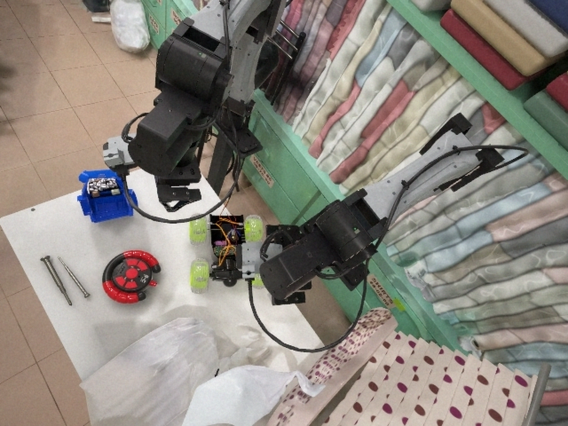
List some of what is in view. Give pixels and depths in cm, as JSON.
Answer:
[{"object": "long metal rod", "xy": [60, 287], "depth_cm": 55.1}, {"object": "toy car", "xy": [200, 272], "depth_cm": 58.6}]

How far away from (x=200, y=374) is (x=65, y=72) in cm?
221.2

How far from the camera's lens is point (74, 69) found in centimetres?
196.8

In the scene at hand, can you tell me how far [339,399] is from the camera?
61.80 inches

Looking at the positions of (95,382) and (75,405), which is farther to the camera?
(75,405)

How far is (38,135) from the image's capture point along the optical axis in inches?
66.25

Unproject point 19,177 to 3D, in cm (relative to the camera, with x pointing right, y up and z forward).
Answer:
(-134.1, 18.2, 154.7)

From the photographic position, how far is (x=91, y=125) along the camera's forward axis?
5.976 feet

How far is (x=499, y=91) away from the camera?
84.4 cm

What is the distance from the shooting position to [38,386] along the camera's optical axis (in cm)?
120.7

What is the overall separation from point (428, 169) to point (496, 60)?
0.691 m

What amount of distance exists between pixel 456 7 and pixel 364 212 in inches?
31.62

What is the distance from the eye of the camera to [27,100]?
1755mm

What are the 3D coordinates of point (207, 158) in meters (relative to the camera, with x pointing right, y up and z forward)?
(-0.501, 0.356, 1.995)

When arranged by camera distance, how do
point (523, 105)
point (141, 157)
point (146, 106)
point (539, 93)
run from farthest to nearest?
1. point (146, 106)
2. point (523, 105)
3. point (539, 93)
4. point (141, 157)

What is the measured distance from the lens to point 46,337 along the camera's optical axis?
1286 mm

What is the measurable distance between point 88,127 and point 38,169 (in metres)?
0.374

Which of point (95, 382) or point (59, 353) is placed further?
point (59, 353)
